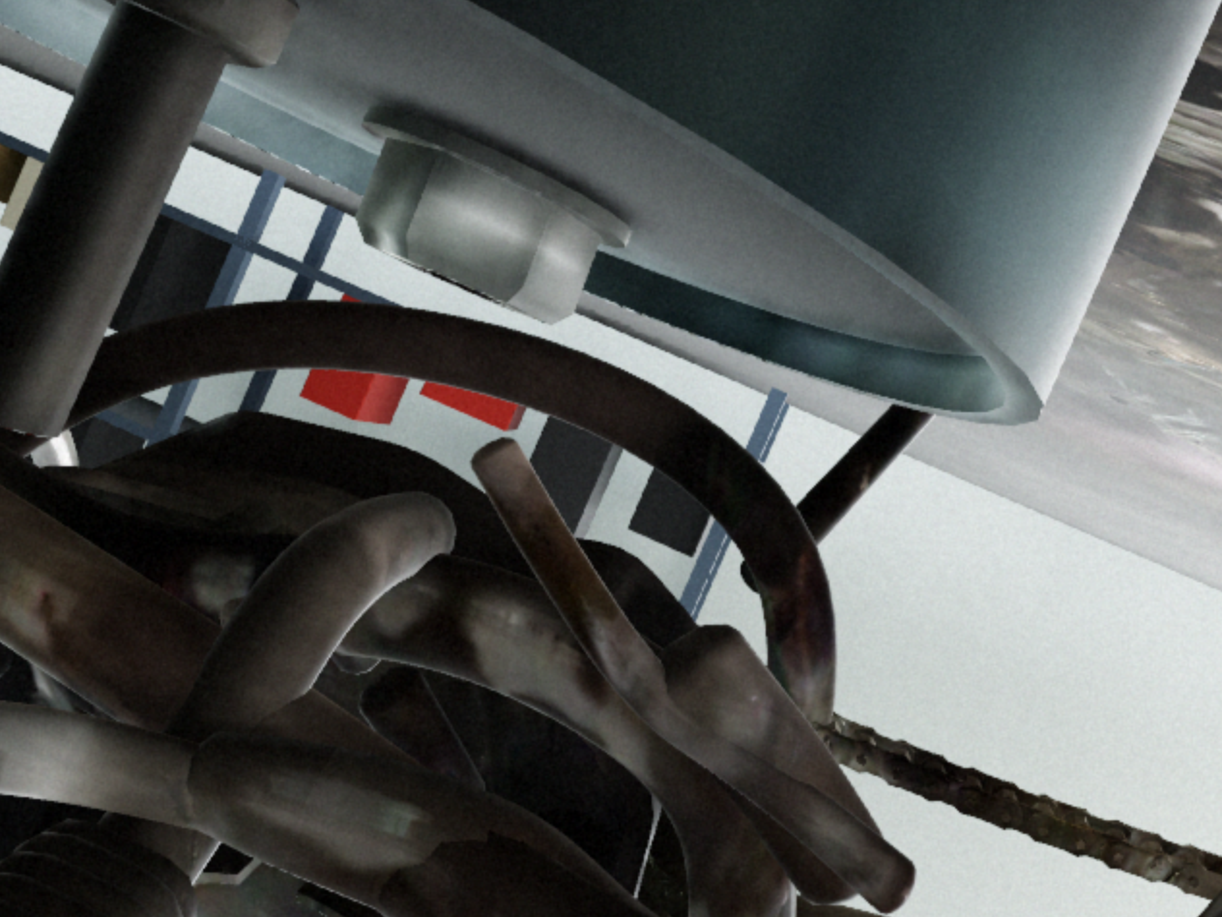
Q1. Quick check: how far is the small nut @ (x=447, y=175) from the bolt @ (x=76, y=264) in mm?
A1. 30 millimetres or so.

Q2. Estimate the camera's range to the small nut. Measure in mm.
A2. Roughly 85 millimetres.

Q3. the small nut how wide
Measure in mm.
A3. roughly 16 millimetres

